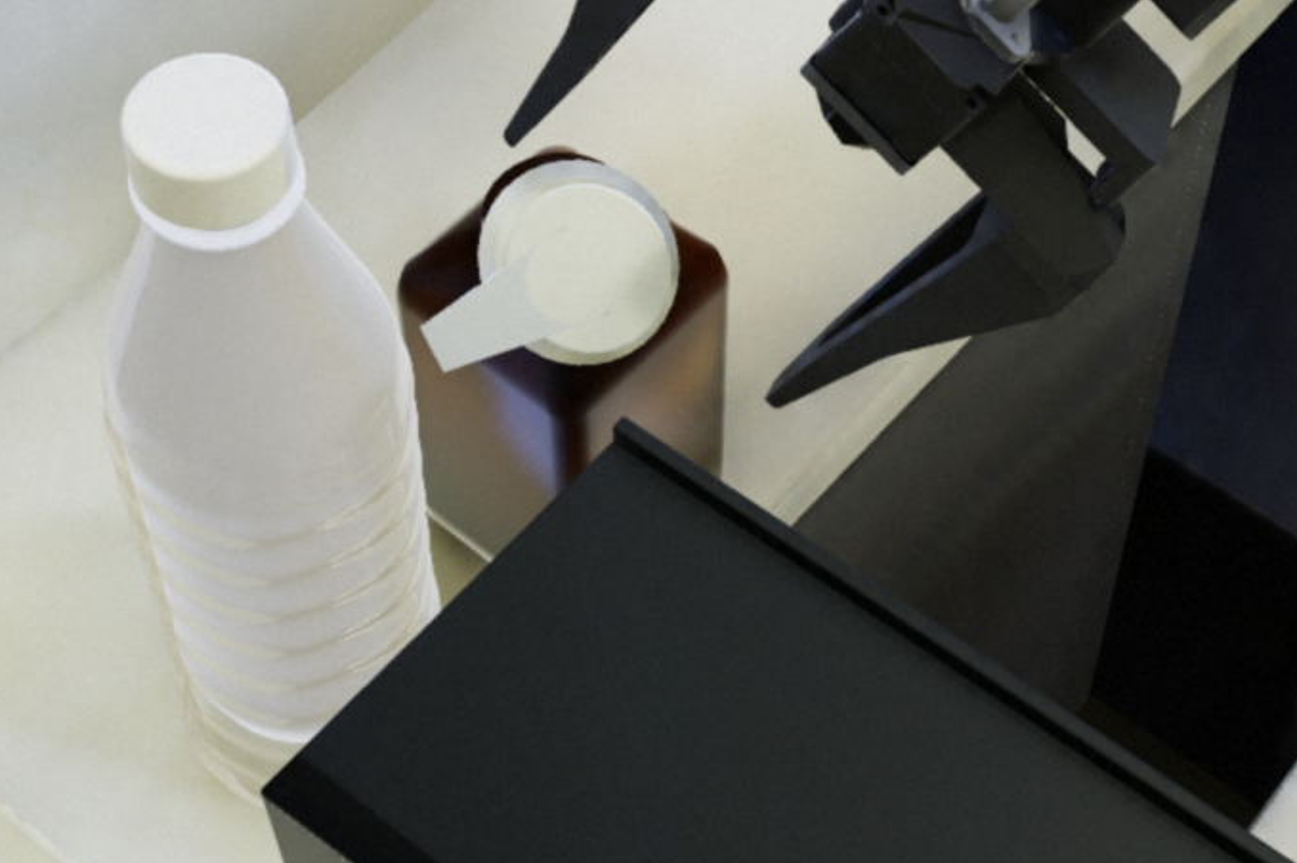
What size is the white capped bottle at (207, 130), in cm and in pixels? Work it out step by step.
Actual size ≈ 3.3 cm
Edge pixels: (192, 55), (227, 228)
Size in the image = √((227 − 192)² + (228 − 55)²) = 177 px
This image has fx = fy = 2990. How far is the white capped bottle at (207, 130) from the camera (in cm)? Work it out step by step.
Depth = focal length × actual size / size in the image = 2990 × 3.3 / 177 = 55.7 cm
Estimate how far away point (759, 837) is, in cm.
43.3
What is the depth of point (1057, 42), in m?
0.555
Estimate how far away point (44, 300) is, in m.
0.778
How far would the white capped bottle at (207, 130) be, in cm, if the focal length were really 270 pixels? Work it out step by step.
Depth = focal length × actual size / size in the image = 270 × 3.3 / 177 = 5.0 cm
